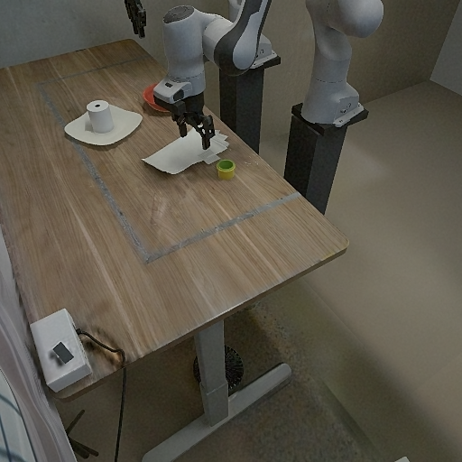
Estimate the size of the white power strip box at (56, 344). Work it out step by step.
Actual span ≈ 14.3 cm
Edges: (46, 316), (71, 383)
Span in pixels = √((71 − 46)² + (383 − 316)²) = 72 px
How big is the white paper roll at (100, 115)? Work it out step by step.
Actual span ≈ 10.2 cm
Edges: (96, 101), (105, 132)
Span in pixels = √((105 − 96)² + (132 − 101)²) = 32 px
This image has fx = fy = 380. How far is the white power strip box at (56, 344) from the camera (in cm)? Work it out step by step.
Depth = focal length × actual span / span in pixels = 380 × 14.3 / 72 = 75.5 cm
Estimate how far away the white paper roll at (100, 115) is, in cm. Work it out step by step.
Depth = focal length × actual span / span in pixels = 380 × 10.2 / 32 = 121.1 cm
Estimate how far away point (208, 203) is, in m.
1.04
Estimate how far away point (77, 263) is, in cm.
90.4
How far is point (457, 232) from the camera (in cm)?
212.3
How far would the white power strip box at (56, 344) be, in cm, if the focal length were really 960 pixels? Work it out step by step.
Depth = focal length × actual span / span in pixels = 960 × 14.3 / 72 = 190.7 cm
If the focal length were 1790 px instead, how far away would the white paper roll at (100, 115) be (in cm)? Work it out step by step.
Depth = focal length × actual span / span in pixels = 1790 × 10.2 / 32 = 570.6 cm
